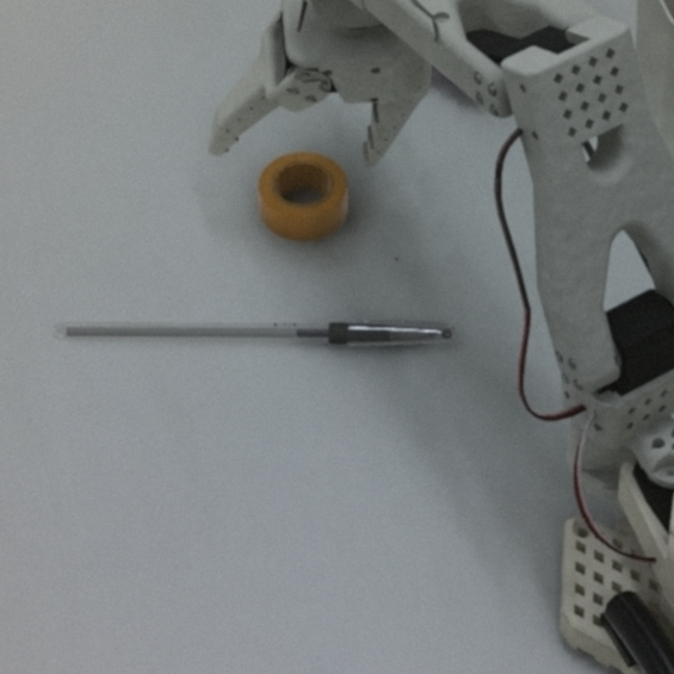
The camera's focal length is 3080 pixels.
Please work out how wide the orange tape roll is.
0.04 m
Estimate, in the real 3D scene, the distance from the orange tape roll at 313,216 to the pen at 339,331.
0.06 m
